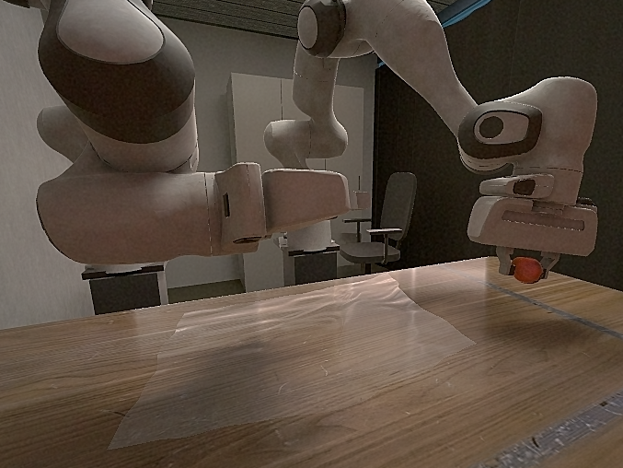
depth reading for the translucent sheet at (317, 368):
36.8 cm.
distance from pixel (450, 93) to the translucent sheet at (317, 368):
54.4 cm.
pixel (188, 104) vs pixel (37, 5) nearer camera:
Pixel (188, 104).
